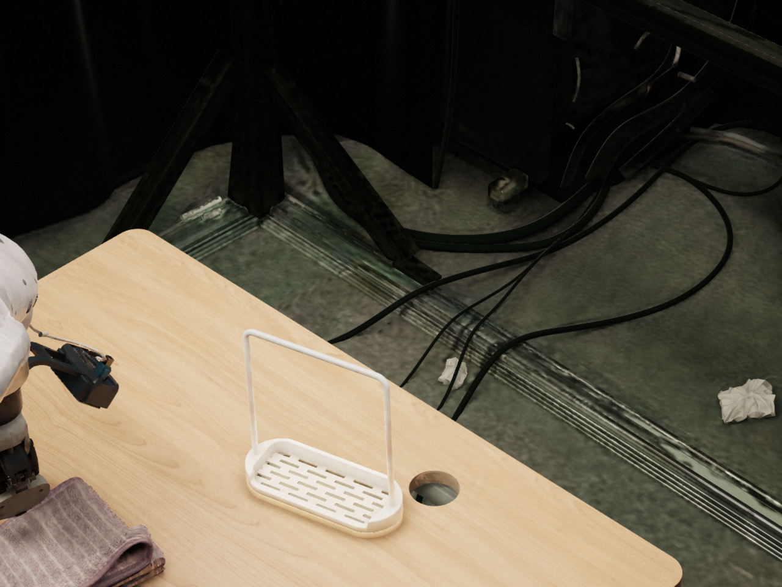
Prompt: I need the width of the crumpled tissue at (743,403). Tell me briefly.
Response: 0.08 m, roughly.

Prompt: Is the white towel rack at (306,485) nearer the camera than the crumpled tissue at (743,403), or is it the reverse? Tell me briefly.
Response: Closer: the white towel rack

